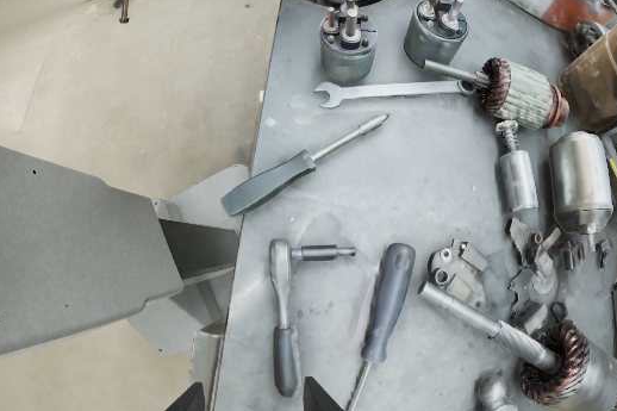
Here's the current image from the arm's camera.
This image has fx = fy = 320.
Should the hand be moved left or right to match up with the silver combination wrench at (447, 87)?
Right
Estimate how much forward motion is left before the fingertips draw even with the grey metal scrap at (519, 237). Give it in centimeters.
10.2 cm
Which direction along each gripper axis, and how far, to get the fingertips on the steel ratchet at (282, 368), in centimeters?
1.9 cm right, 7.1 cm down and 9.4 cm forward
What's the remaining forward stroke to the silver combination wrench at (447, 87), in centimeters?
16.0 cm
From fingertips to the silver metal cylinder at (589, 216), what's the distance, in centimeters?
27.7 cm
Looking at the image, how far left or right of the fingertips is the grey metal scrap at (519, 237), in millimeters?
226 mm right
